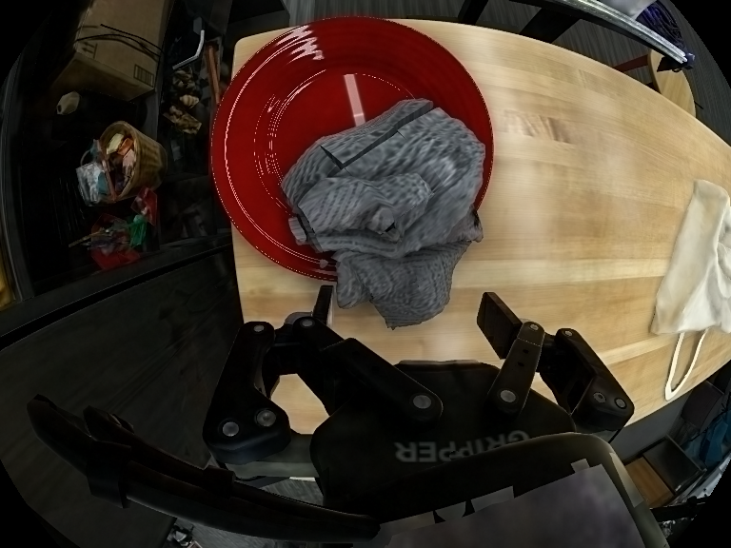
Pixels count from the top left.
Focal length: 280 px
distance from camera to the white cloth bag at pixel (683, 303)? 220 millimeters.
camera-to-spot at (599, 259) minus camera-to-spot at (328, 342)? 162 millimeters.
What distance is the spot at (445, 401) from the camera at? 76 millimeters.
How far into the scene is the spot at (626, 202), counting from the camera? 241 millimeters.
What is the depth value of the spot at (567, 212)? 249 millimeters.
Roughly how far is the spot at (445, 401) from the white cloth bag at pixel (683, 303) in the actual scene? 466 millimeters.
